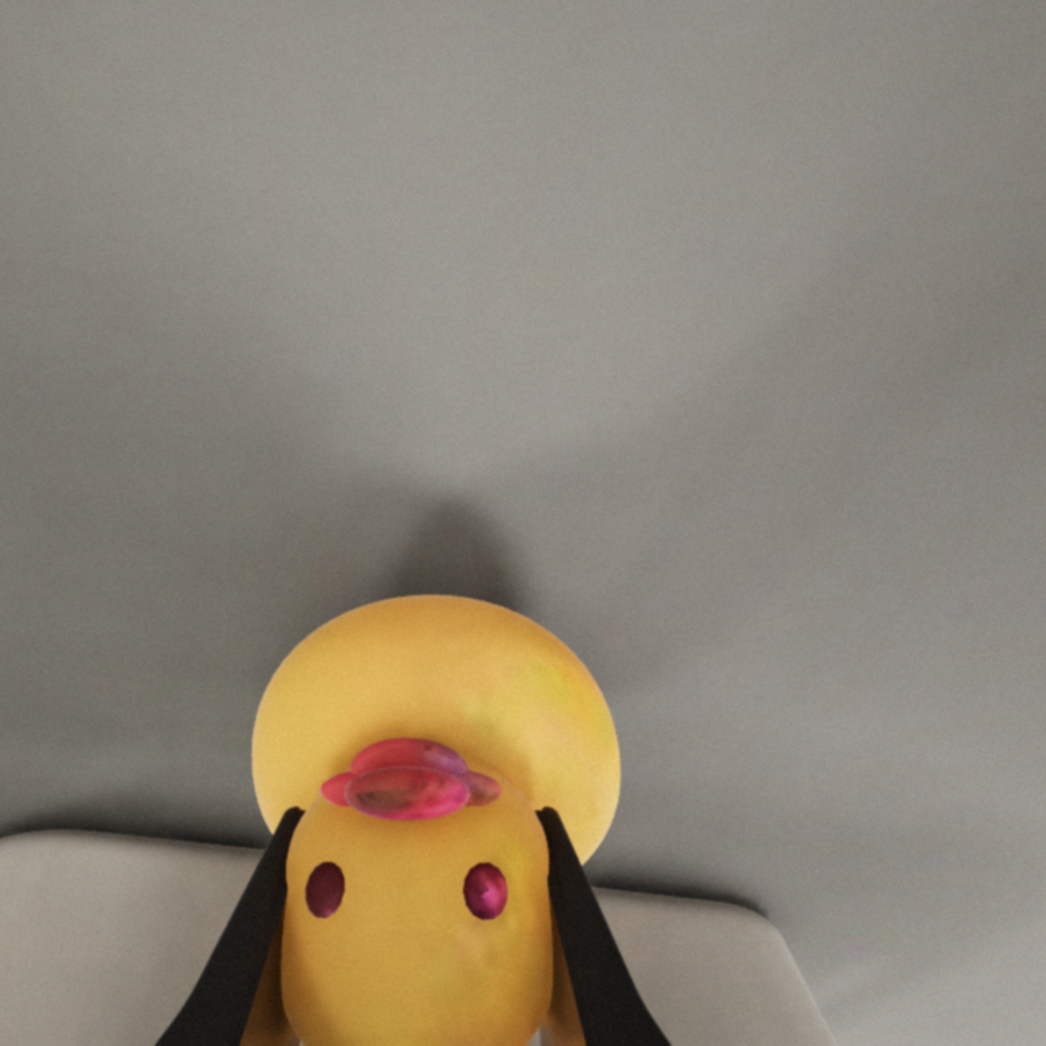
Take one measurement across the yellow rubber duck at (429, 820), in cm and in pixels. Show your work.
True span ≈ 5.7 cm
Edge pixels: (264, 820), (611, 820)
Apparent span = 611 - 264 = 347 px
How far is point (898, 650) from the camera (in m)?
0.162
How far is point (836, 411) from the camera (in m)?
0.123
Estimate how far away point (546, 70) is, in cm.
9.0
